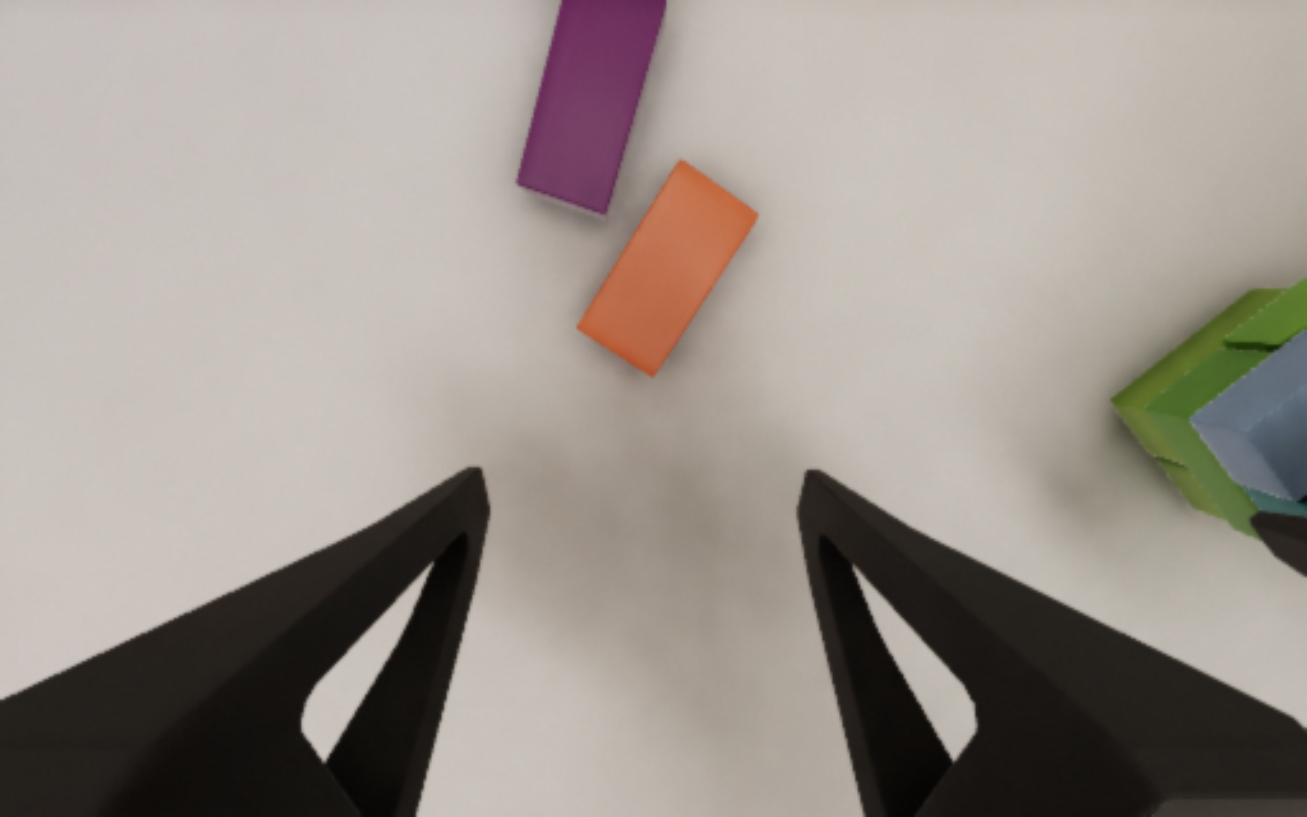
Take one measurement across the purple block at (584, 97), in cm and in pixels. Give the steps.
Physical size ≈ 2.9 cm
Edge pixels: (540, 86), (640, 111)
Size in pixels = √((640 - 540)² + (111 - 86)²) = 103 px
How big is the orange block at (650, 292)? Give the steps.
Physical size ≈ 5.7 cm
Edge pixels: (613, 351), (720, 186)
Size in pixels = √((720 - 613)² + (351 - 186)²) = 197 px
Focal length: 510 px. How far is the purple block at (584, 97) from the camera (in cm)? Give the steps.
Distance from the camera = focal length · physical size / size in pixels = 510 · 2.9 / 103 = 14.4 cm
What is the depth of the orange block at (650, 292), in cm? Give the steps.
Distance from the camera = focal length · physical size / size in pixels = 510 · 5.7 / 197 = 14.8 cm
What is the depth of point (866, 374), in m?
0.17
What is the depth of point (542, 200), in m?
0.16
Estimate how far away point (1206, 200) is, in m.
0.16
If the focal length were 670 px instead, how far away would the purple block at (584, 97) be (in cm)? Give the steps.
Distance from the camera = focal length · physical size / size in pixels = 670 · 2.9 / 103 = 18.9 cm
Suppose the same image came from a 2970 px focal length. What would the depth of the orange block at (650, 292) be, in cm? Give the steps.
Distance from the camera = focal length · physical size / size in pixels = 2970 · 5.7 / 197 = 85.9 cm
